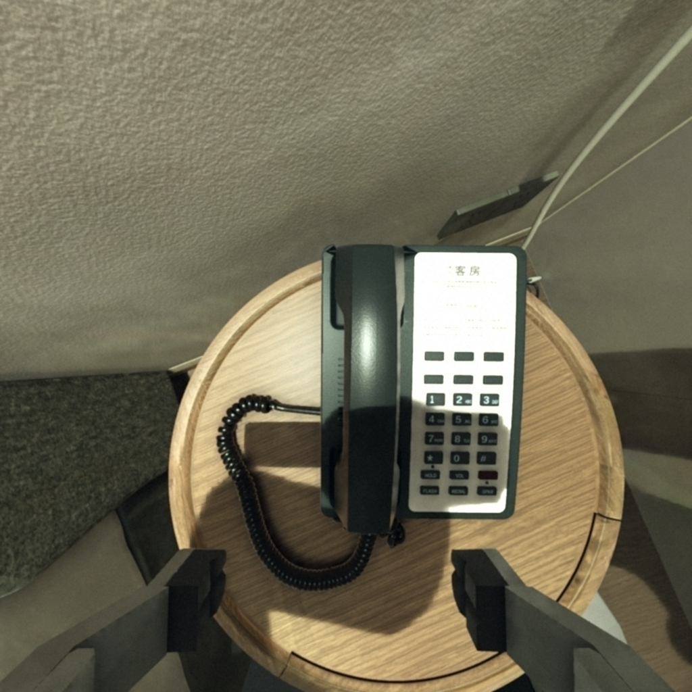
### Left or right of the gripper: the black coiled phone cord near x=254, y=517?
Left.

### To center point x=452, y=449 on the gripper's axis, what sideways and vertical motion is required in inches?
Right by 3.3in, then up by 0.1in.

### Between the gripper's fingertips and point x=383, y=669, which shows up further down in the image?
Point x=383, y=669.

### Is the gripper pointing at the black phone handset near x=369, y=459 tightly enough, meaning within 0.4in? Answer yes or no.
No.

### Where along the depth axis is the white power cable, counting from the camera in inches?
About 8.6in.

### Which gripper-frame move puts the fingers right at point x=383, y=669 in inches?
Right by 1.4in, then down by 7.7in, then forward by 5.6in.

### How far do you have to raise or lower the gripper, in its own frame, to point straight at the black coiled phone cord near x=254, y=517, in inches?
Down by 2.3in.

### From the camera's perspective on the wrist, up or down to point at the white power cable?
Up.

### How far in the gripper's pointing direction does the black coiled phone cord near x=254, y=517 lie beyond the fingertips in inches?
About 5.1in.

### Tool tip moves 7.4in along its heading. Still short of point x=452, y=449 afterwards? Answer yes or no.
No.

